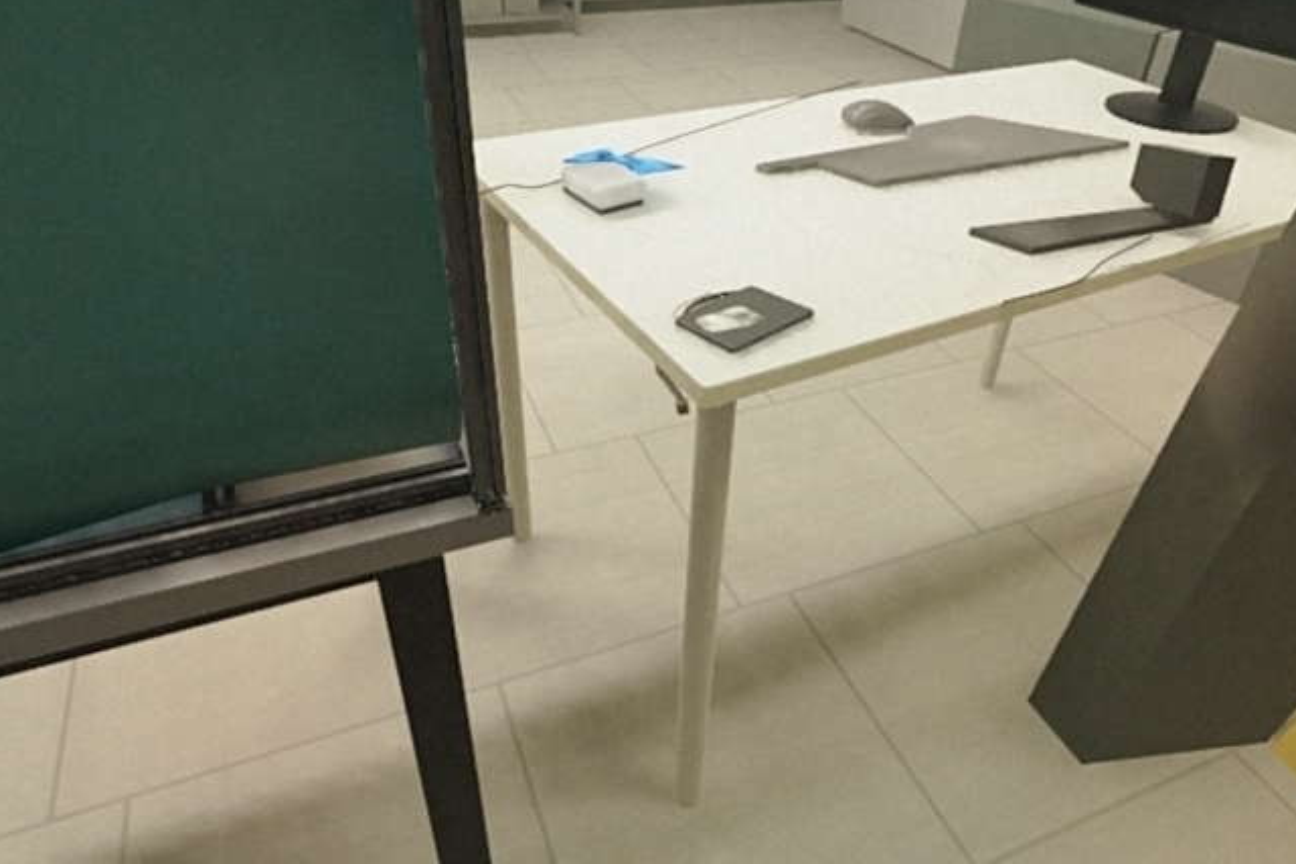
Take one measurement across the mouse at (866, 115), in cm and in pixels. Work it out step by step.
Physical size ≈ 10.0 cm
Edges: (840, 115), (909, 115)
Apparent size = 909 − 840 = 69 px
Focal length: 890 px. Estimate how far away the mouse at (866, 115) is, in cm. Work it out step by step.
Depth = focal length × physical size / apparent size = 890 × 10.0 / 69 = 129.0 cm
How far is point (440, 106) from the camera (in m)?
0.45
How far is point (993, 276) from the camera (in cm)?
95.4
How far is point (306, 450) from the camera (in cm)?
57.3
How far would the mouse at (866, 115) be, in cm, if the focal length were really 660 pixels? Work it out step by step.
Depth = focal length × physical size / apparent size = 660 × 10.0 / 69 = 95.7 cm
